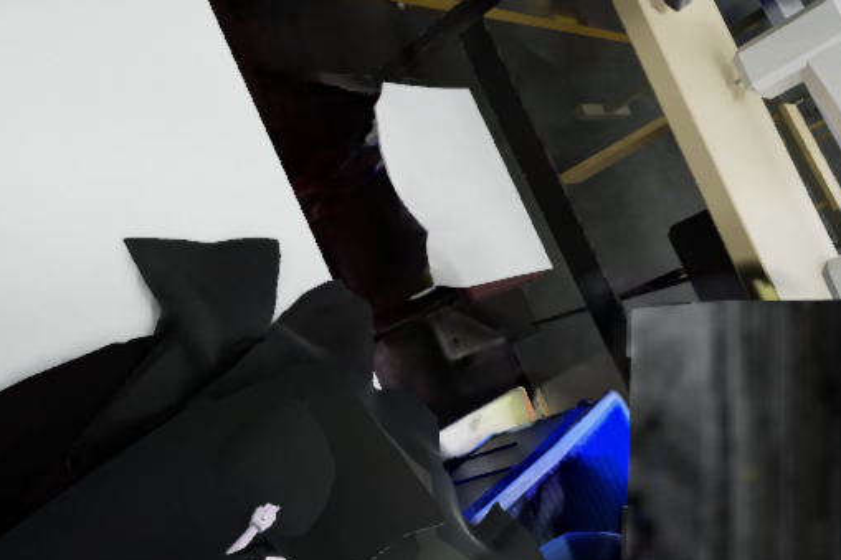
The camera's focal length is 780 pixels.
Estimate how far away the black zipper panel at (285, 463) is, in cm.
34.7
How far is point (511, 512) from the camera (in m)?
1.009
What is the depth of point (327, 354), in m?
0.449
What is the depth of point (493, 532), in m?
0.448
